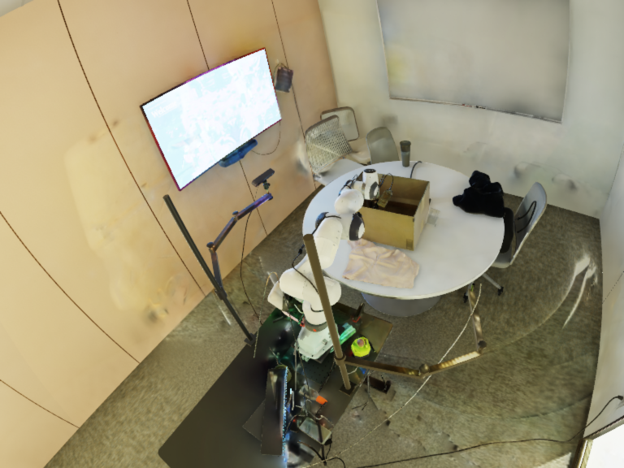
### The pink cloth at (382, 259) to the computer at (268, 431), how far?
Approximately 1.10 m.

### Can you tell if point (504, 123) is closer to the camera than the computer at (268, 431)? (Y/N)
N.

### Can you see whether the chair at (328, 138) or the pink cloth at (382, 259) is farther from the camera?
The chair.

